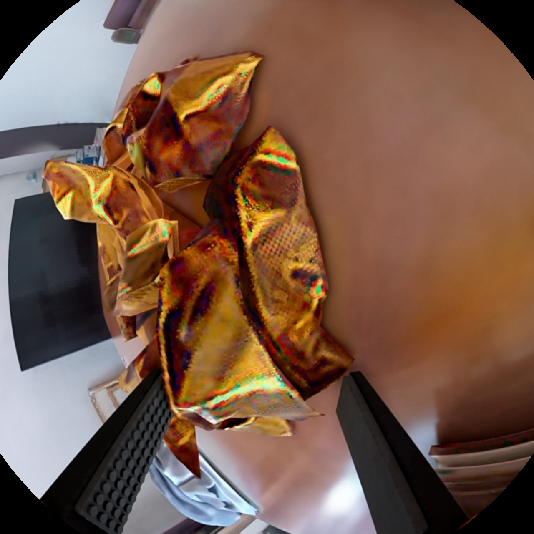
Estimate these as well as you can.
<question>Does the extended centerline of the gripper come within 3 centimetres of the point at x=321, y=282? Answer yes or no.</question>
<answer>no</answer>
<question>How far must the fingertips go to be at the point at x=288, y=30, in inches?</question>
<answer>About 6.4 inches.</answer>
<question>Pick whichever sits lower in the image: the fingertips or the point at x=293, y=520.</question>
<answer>The point at x=293, y=520 is lower in the image.</answer>
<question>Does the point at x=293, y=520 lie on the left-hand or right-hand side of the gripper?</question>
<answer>Right, as far as I can tell.</answer>
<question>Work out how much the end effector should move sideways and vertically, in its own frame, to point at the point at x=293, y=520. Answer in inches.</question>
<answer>You'd move 1.7 inches right and 13.2 inches down.</answer>
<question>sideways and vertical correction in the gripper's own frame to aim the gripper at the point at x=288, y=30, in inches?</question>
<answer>Move 0.6 inches right and 6.3 inches up.</answer>
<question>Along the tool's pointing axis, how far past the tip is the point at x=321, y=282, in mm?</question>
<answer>6 millimetres forward.</answer>
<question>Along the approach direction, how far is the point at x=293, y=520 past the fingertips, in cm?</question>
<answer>Close to 3.7 centimetres.</answer>
